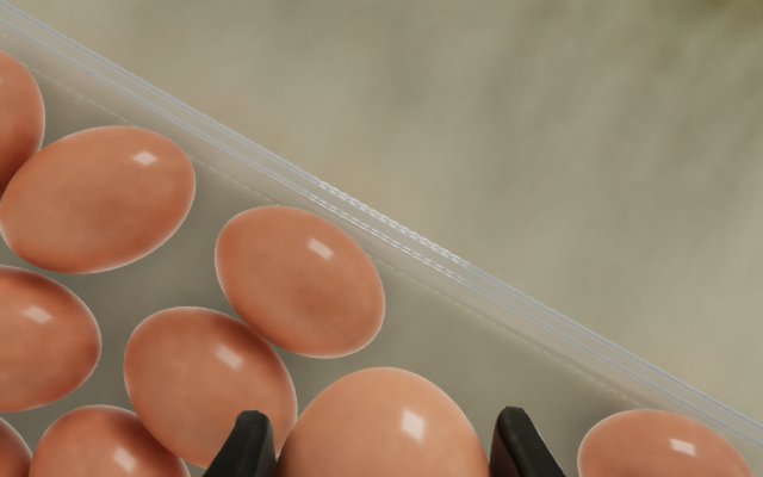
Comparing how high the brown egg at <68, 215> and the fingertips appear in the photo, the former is higher.
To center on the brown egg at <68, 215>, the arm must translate left.
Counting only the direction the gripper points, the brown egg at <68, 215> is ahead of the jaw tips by 7 cm.
